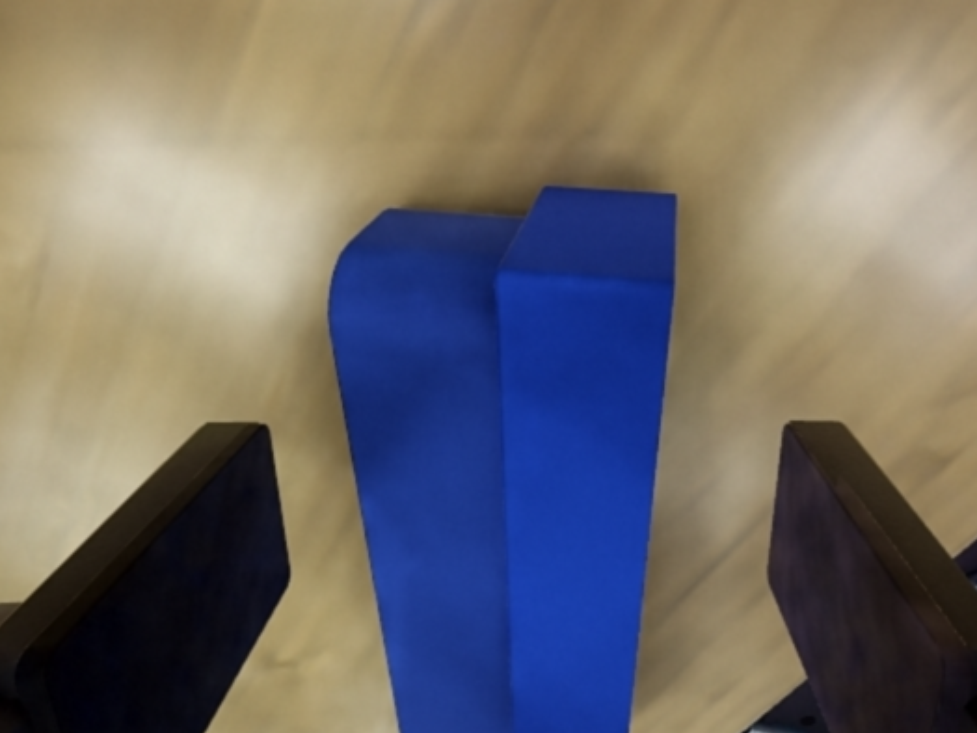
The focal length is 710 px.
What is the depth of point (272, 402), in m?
0.12
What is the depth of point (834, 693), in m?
0.07
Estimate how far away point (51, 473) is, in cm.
12.6
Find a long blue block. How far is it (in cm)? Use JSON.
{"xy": [447, 333], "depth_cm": 8.1}
